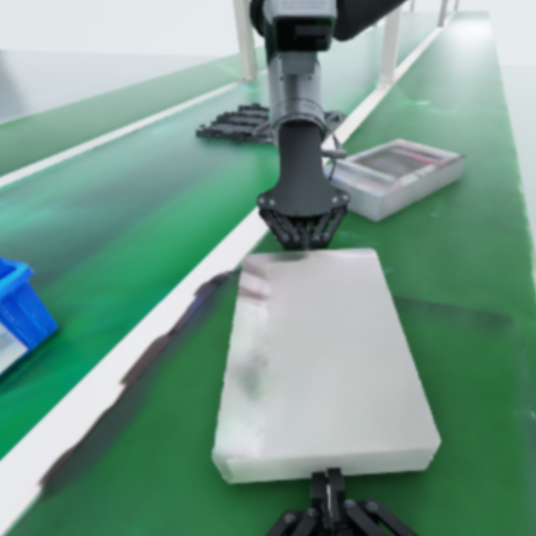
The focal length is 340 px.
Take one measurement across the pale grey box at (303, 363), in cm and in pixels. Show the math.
Actual span ≈ 11.7 cm
Endpoints: (225, 369), (411, 356)
Span in pixels = √((411 - 225)² + (369 - 356)²) = 186 px
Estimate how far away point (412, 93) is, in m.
0.928
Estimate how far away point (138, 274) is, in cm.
35.7
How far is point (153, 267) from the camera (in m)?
0.367
